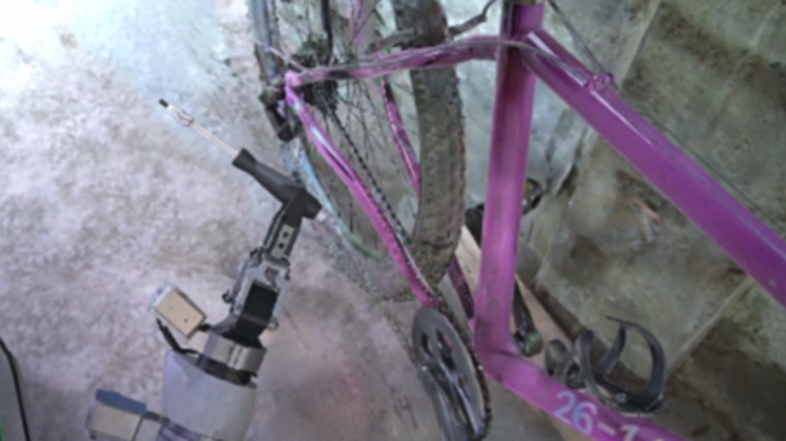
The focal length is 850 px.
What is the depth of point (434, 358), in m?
0.940
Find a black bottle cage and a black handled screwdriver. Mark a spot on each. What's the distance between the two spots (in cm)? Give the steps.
Black bottle cage: at (559, 370), depth ≈ 72.9 cm
Black handled screwdriver: at (281, 188), depth ≈ 74.3 cm
Gap across the image ≈ 28.7 cm
Depth gap = 74.3 - 72.9 = 1.4 cm
Total distance = √(gap across the image² + depth gap²) = √(28.7² + 1.4²) = 28.7 cm
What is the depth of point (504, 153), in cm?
77.5
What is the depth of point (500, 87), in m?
0.748
